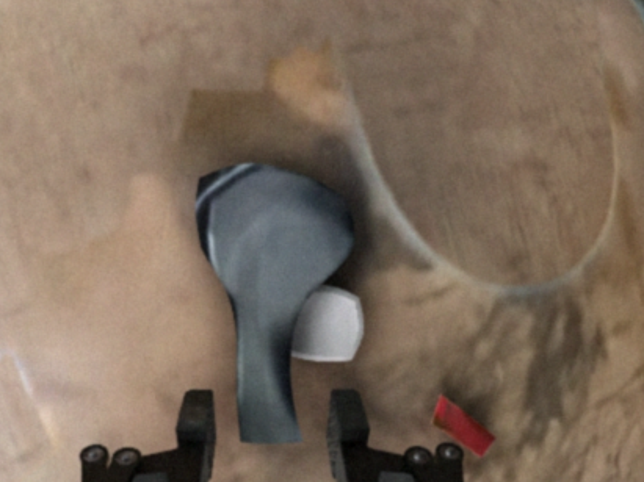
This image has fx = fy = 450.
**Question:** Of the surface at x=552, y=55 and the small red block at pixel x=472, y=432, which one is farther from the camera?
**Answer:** The surface at x=552, y=55.

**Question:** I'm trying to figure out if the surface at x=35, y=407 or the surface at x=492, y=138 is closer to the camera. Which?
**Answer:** The surface at x=35, y=407.

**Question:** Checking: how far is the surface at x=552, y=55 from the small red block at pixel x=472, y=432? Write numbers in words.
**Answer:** Fourteen centimetres.

